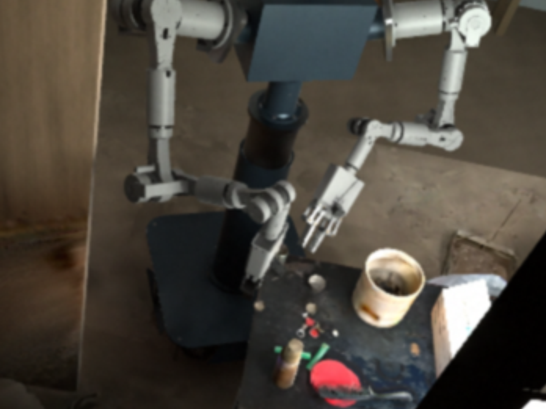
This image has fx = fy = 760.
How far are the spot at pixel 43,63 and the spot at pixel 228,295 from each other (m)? 1.21
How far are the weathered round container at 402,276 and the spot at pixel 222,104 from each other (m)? 1.80
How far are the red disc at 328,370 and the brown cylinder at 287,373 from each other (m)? 0.12
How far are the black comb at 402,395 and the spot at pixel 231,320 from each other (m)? 0.80
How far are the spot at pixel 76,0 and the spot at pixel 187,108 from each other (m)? 2.08
